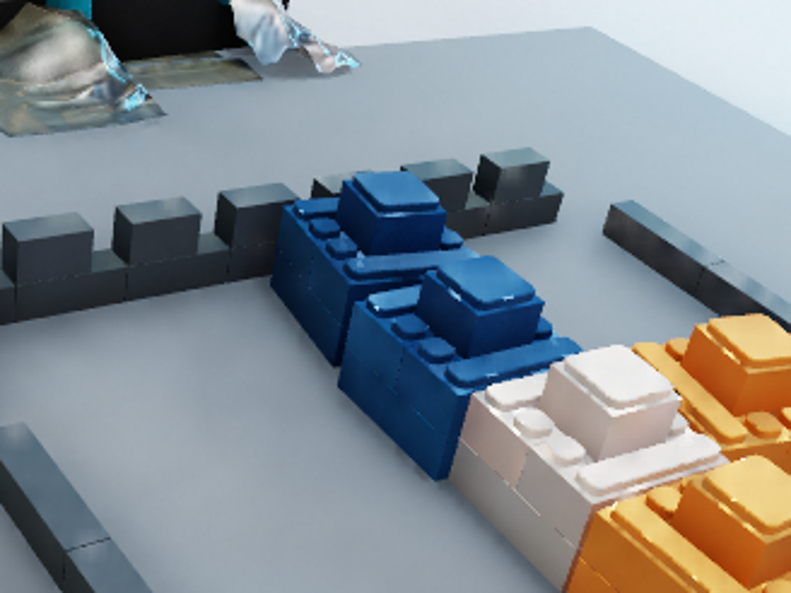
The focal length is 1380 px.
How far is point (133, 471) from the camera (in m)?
0.236
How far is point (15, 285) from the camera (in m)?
0.263
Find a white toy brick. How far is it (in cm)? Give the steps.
Pixel: (558, 420)
Edges: (487, 518), (665, 377)
Span in pixels = sqrt((665 - 487)^2 + (518 - 377)^2) = 227 px
Actual span ≈ 3.8 cm
Depth = focal length * actual span / span in pixels = 1380 * 3.8 / 227 = 23.1 cm
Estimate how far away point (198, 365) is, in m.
0.266
